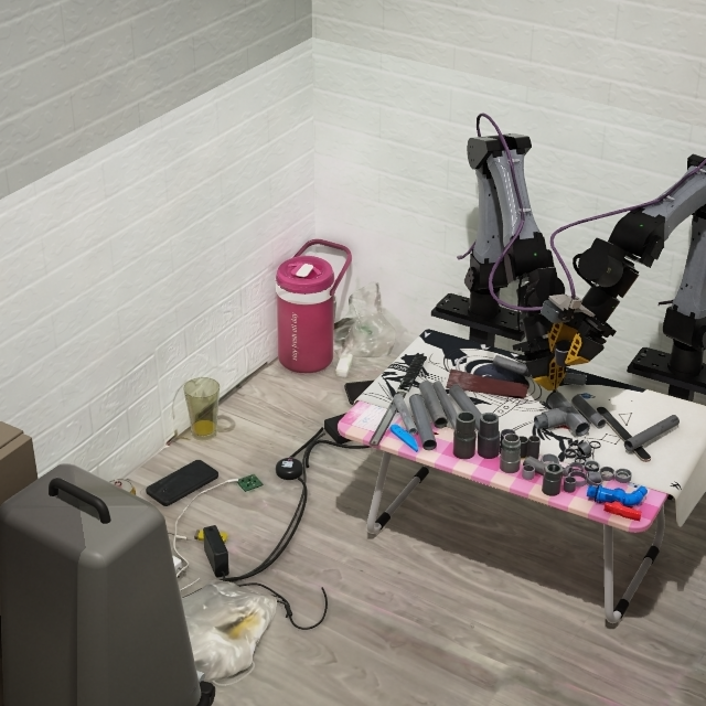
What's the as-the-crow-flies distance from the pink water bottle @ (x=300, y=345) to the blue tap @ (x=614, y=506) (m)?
1.06 meters.
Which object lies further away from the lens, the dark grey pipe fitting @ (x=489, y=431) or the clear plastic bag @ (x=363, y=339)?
The clear plastic bag.
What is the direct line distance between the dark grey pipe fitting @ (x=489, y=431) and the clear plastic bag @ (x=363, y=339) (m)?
0.87 meters.
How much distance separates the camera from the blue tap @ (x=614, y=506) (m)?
2.37 meters.
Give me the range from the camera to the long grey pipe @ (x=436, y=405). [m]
2.61 meters.
